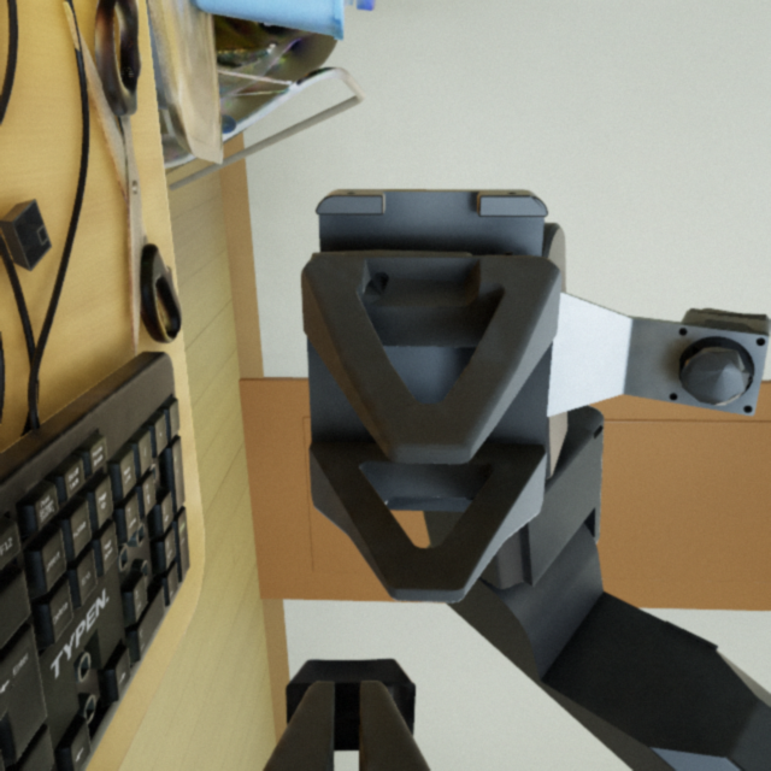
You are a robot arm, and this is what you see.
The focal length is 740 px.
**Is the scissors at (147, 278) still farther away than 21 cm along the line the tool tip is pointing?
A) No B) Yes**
B) Yes

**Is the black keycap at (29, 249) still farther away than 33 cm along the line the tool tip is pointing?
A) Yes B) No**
B) No

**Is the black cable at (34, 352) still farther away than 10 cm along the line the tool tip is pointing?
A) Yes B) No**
A) Yes

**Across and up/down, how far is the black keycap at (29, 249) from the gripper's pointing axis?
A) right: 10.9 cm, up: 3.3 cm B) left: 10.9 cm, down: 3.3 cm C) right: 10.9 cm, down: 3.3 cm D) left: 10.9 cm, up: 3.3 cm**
D) left: 10.9 cm, up: 3.3 cm

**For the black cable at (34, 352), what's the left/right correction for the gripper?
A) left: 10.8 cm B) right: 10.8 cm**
A) left: 10.8 cm

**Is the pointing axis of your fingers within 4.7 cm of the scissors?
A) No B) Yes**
A) No

